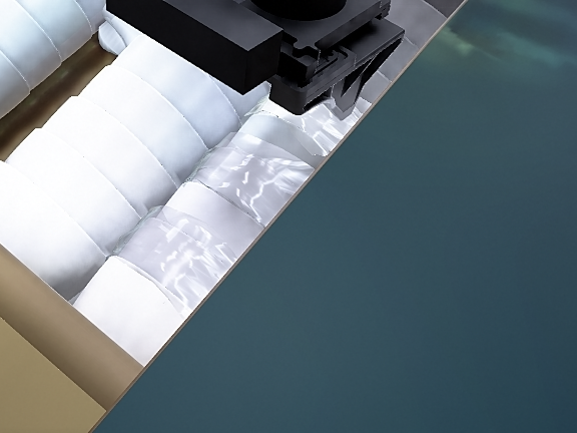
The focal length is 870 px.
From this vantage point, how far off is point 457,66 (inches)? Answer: Estimated at 9.7 inches.
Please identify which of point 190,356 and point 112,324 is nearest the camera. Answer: Should be point 190,356.
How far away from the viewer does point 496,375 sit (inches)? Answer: Approximately 7.9 inches.
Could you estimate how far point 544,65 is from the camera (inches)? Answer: Roughly 9.6 inches from the viewpoint.
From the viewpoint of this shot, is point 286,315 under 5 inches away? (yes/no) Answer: no
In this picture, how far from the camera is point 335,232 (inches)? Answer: Roughly 8.8 inches.
